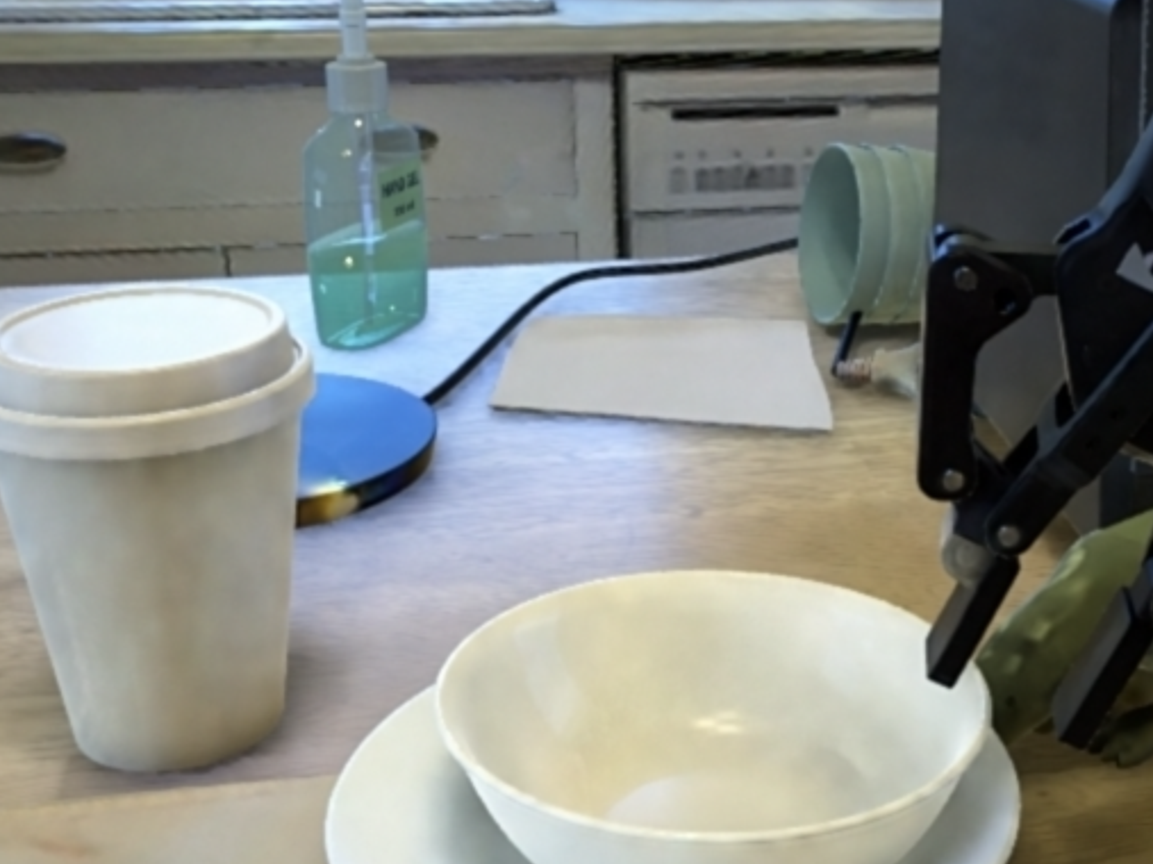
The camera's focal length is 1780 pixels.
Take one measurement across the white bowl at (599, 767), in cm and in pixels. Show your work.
Actual size ≈ 12.5 cm
Opposite edges: (448, 750), (979, 750)
Apparent size = 979 − 448 = 531 px
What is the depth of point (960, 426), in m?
0.401
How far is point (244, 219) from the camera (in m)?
1.802
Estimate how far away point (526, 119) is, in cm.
183.3
